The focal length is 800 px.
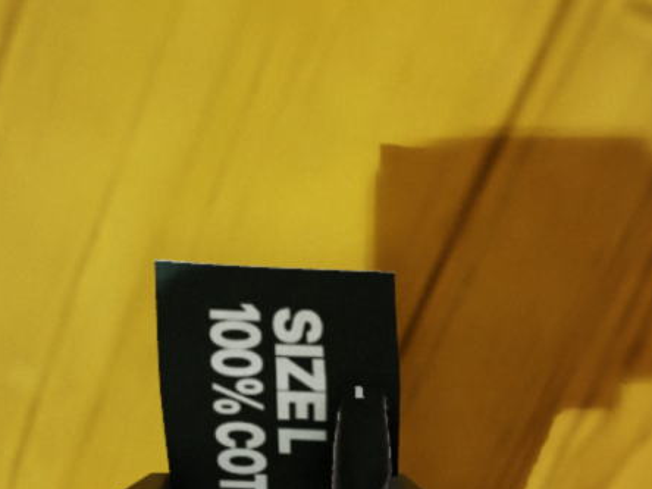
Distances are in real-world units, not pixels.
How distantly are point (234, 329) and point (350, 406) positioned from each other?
2.4 centimetres

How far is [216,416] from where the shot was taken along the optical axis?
143 millimetres

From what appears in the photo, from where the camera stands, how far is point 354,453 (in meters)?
0.13

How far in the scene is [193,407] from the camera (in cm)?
14.3

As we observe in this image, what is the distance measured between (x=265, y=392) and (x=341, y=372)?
1.4cm

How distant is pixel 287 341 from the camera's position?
13.9 centimetres

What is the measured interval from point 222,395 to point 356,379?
0.02m

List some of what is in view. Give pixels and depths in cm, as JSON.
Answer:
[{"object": "black tag", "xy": [322, 378], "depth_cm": 14.0}]

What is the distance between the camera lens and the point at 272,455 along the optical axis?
145mm

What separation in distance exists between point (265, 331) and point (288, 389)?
0.01 m

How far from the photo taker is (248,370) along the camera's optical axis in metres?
0.14

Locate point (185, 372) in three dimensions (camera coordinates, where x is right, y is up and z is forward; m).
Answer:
(-0.025, -0.022, 0.141)

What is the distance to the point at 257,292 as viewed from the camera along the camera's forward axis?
138mm

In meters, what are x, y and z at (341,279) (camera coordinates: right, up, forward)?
(0.003, -0.006, 0.137)

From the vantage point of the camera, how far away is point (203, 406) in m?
0.14
